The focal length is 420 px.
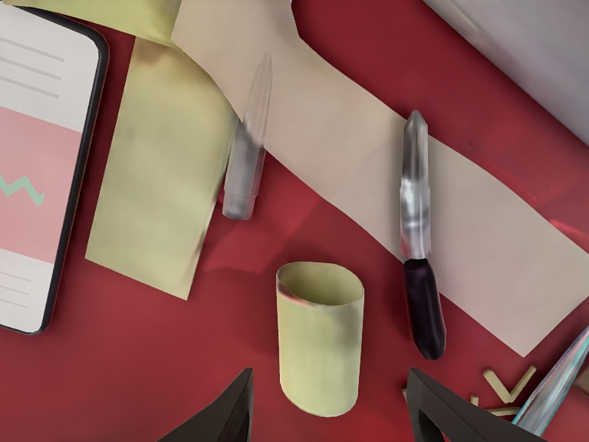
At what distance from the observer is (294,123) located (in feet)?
0.553

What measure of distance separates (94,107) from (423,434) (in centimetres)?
17.1

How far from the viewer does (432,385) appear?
0.438 ft

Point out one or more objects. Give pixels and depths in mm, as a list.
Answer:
- scissors (537, 416): 210 mm
- small beige strips (501, 393): 211 mm
- yellow paper roll (321, 377): 174 mm
- marker pen (255, 130): 165 mm

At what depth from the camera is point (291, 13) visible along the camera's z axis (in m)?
0.152

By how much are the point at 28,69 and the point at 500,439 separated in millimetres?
197

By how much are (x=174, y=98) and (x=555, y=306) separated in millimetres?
195

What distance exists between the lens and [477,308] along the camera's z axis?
0.198 meters

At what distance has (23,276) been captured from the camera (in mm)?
191

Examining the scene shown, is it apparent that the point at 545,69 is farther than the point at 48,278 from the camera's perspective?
No

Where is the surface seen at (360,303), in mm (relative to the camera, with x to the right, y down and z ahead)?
(26, 33, 169)

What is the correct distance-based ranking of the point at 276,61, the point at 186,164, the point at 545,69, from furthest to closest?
the point at 186,164
the point at 276,61
the point at 545,69

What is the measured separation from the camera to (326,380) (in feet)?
0.571

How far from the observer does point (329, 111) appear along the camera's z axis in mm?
168

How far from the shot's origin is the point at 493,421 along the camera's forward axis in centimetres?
10.7

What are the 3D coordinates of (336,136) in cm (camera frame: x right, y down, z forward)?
(1.7, -3.5, 17.3)

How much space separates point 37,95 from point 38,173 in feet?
0.103
